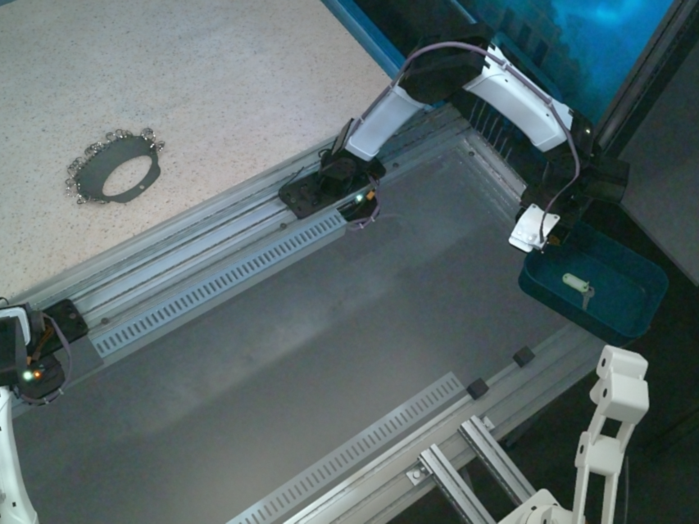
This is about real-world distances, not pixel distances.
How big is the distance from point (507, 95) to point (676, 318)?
4.793ft

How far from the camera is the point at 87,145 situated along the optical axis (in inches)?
61.87

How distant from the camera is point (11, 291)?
55.53 inches

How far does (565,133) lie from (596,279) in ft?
1.30

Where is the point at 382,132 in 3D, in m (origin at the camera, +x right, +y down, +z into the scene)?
(0.053, -0.211, 1.403)

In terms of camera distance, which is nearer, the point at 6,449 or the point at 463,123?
the point at 6,449

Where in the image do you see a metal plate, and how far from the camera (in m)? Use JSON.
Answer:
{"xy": [138, 146], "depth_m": 1.580}

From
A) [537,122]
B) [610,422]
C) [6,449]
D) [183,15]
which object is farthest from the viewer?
[610,422]

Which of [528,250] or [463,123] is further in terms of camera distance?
[463,123]

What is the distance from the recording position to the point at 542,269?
1571mm

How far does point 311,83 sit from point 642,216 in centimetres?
69.5

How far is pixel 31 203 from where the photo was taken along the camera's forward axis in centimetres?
149.6

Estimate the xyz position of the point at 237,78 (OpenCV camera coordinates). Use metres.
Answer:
(-0.220, -0.361, 1.698)

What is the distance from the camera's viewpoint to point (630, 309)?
155.6cm

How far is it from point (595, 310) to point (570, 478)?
0.80 m

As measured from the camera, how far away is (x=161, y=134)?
1606mm

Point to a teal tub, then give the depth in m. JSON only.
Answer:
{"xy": [619, 302], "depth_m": 1.559}

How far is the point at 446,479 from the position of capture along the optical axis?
1.32m

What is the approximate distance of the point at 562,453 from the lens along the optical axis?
2220 millimetres
